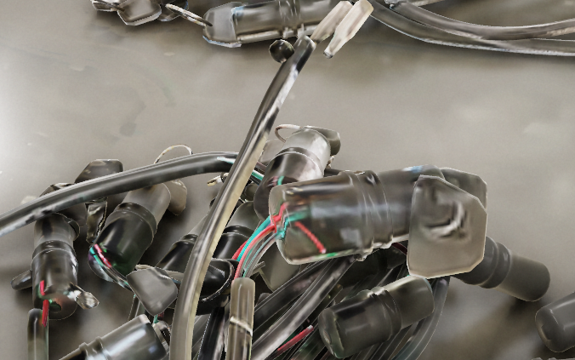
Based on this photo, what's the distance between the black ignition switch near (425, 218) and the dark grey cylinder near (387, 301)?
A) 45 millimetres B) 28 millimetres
A) 45 millimetres
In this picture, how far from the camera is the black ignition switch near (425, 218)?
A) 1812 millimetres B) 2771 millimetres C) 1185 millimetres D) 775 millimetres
D) 775 millimetres
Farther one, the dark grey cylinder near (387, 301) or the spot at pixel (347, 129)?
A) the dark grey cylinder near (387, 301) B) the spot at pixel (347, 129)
B) the spot at pixel (347, 129)
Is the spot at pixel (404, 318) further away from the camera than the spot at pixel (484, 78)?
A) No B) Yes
A) No
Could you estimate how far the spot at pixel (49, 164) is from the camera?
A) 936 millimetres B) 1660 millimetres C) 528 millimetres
A) 936 millimetres
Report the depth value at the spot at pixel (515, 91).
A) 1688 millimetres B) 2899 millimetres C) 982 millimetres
C) 982 millimetres
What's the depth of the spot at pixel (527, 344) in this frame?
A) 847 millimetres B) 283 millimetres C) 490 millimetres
A) 847 millimetres
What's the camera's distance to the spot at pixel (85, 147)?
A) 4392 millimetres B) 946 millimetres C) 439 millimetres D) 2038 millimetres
B) 946 millimetres
